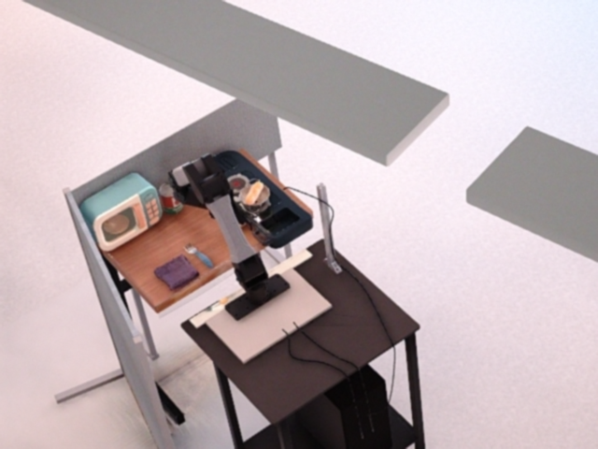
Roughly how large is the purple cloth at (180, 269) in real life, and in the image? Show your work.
True size ≈ 10.1 cm
Endpoints: (163, 281), (191, 263)
Size in the image = sqrt((191 - 163)^2 + (281 - 263)^2) = 33 px
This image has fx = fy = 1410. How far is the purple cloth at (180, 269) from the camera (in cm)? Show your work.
Depth = focal length * true size / size in the image = 1410 * 10.1 / 33 = 431.5 cm
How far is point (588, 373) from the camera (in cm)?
477.1
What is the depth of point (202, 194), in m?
4.05
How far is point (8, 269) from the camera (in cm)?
542.7
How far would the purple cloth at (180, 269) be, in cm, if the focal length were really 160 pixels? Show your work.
Depth = focal length * true size / size in the image = 160 * 10.1 / 33 = 49.0 cm
